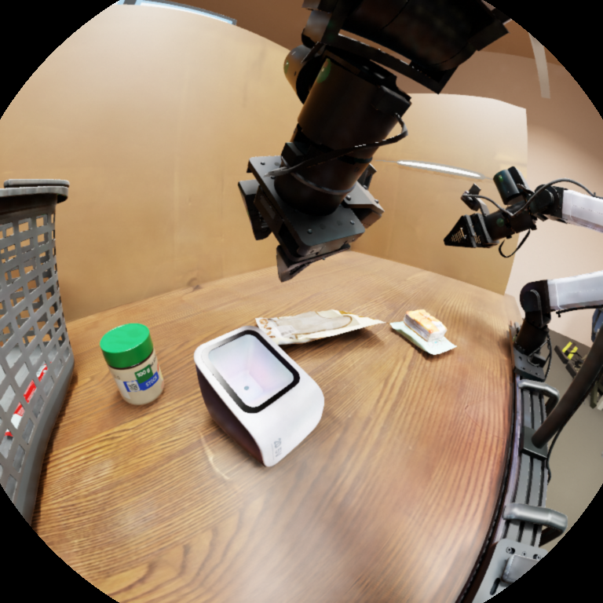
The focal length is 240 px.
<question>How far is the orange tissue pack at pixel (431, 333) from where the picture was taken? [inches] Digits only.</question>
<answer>14.7</answer>
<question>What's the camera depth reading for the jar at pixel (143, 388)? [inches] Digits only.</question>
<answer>9.1</answer>
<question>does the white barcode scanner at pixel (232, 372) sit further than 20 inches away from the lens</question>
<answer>No.</answer>
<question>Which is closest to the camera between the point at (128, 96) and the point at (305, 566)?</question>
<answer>point at (305, 566)</answer>
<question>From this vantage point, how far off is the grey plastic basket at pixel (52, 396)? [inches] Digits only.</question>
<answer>6.4</answer>
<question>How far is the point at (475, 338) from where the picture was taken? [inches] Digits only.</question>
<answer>17.2</answer>
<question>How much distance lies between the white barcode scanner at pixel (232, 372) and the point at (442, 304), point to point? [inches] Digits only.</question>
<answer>23.6</answer>
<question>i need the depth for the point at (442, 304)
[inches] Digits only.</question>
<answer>23.9</answer>
